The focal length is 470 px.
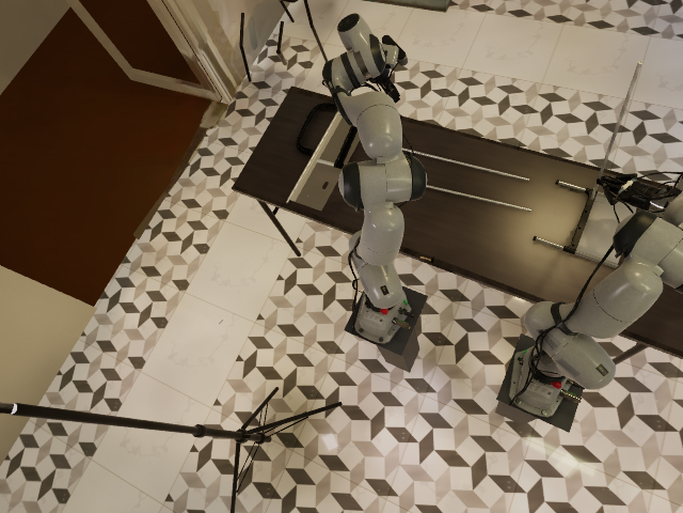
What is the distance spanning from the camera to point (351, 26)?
1.284 m

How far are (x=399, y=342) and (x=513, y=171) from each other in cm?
80.2

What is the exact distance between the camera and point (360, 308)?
1.722m

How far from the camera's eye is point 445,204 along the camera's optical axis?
183.2cm

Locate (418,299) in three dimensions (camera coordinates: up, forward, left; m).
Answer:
(-0.156, 1.700, -0.279)

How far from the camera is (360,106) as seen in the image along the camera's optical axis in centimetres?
117.0

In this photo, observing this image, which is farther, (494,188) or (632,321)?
(494,188)

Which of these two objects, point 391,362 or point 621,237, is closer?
point 621,237

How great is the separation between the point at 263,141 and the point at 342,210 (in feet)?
1.752

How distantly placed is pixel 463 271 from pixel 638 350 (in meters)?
0.721

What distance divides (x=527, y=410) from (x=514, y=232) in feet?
2.056

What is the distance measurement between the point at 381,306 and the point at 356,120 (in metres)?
0.521

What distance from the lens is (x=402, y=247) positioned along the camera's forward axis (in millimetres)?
1797

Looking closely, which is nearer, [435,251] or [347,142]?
[435,251]

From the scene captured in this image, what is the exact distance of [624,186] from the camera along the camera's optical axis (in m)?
1.234

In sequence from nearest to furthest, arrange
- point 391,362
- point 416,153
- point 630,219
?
point 630,219, point 416,153, point 391,362

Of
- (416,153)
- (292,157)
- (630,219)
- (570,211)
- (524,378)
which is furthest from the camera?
(292,157)

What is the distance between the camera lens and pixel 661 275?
1.025 meters

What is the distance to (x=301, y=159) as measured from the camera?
6.735 feet

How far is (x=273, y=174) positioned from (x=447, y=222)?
77.7 centimetres

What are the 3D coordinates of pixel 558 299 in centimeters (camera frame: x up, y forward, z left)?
(-14.7, 160.9, -74.0)

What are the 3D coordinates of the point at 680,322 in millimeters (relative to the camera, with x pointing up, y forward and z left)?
(-209, 1507, -1082)

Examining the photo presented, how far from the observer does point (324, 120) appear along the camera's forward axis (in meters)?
2.112
